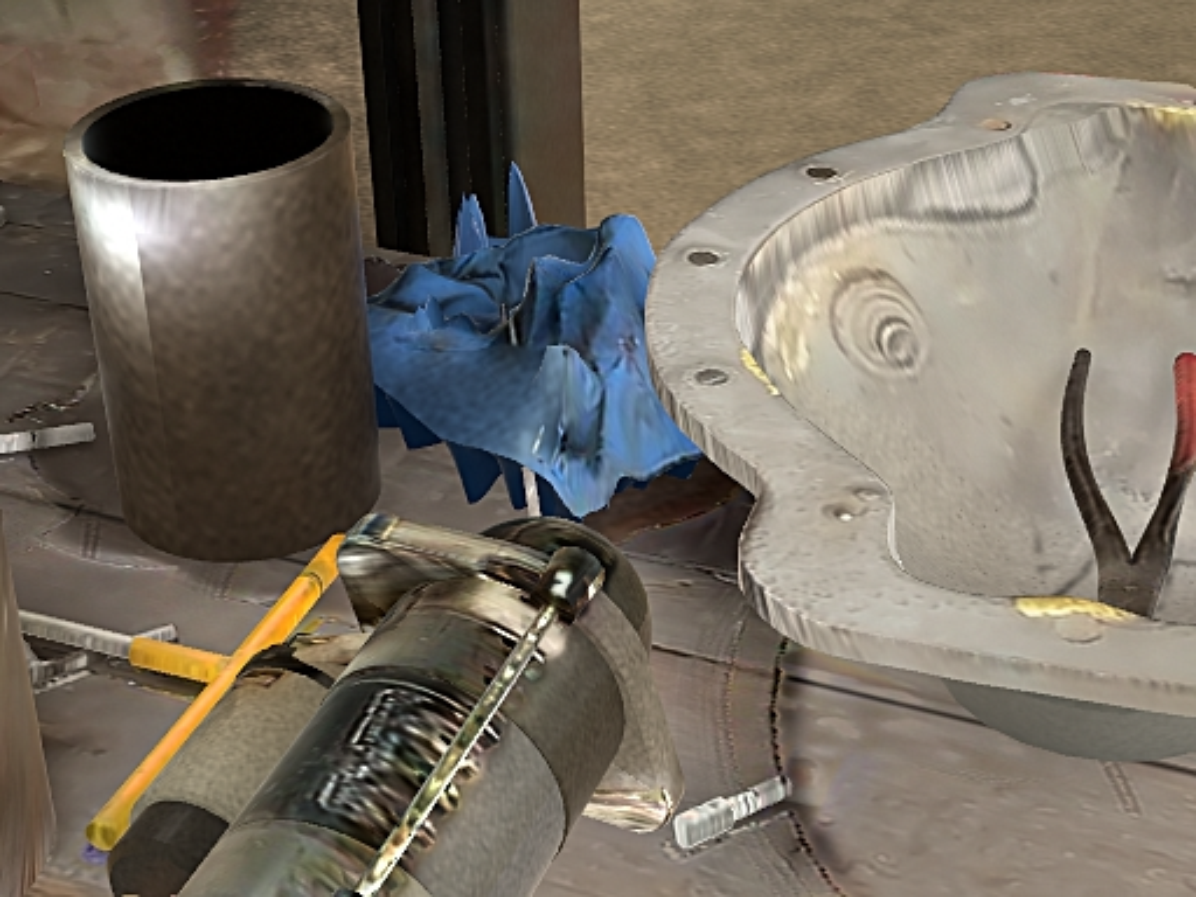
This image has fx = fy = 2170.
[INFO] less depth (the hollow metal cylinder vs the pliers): the pliers
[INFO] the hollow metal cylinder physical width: 9 cm
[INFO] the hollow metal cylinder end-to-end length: 17 cm
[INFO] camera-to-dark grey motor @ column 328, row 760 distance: 54 cm
